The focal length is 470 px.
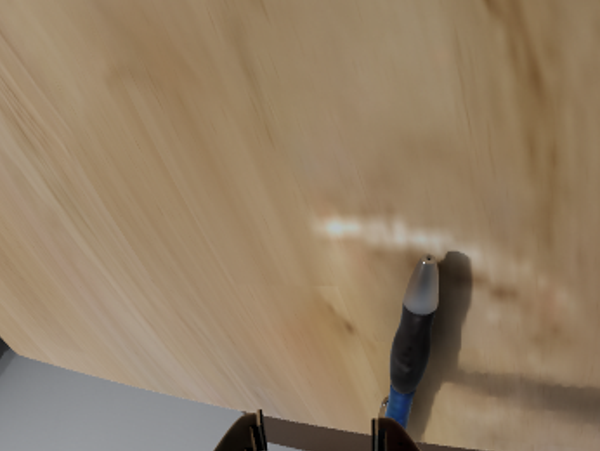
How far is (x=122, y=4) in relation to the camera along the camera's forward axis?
0.121 metres

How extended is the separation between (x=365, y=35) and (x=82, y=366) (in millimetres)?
336

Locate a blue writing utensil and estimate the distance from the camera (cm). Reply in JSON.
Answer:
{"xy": [404, 346], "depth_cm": 13.9}

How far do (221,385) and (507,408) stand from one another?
151 mm

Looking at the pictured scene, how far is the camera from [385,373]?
174 millimetres

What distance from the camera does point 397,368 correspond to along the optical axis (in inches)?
5.77

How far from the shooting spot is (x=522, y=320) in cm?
12.9

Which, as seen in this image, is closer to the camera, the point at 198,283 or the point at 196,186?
the point at 196,186

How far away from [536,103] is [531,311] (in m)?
0.064

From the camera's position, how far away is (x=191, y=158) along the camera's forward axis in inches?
5.79

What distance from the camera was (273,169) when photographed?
13.6cm

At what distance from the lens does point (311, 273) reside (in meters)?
0.156

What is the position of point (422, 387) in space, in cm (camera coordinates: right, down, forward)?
(4.7, 6.2, 17.0)

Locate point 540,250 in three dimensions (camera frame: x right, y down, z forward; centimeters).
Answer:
(6.2, 0.5, 11.2)

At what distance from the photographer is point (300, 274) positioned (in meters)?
0.159

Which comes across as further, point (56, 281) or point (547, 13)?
point (56, 281)

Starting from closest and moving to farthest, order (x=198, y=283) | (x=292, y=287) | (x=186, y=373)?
(x=292, y=287) < (x=198, y=283) < (x=186, y=373)

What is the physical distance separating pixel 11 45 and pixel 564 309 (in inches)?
8.19
